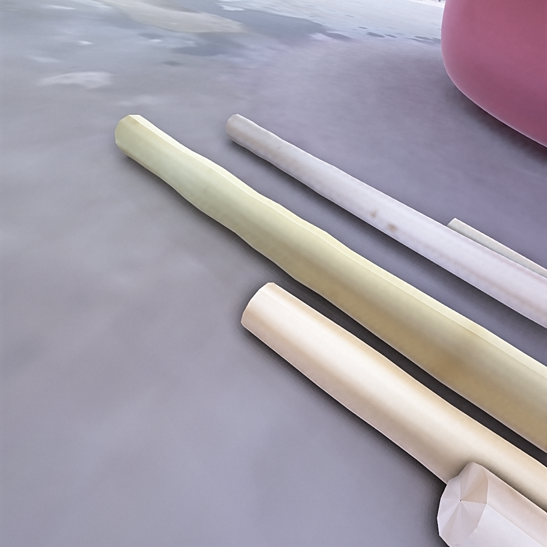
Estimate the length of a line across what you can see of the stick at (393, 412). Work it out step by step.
Real size ~ 1.2 cm
Endpoints: (380, 432), (416, 379)
Size in the image = sqrt((416 - 380)**2 + (432 - 379)**2) = 64 px
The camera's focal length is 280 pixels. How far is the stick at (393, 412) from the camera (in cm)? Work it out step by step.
Depth = focal length * real size / size in the image = 280 * 1.2 / 64 = 5.2 cm
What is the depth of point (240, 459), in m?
0.053
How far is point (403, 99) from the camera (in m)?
0.217
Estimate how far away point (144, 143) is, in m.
0.101
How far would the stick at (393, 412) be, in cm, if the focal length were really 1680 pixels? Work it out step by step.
Depth = focal length * real size / size in the image = 1680 * 1.2 / 64 = 31.5 cm
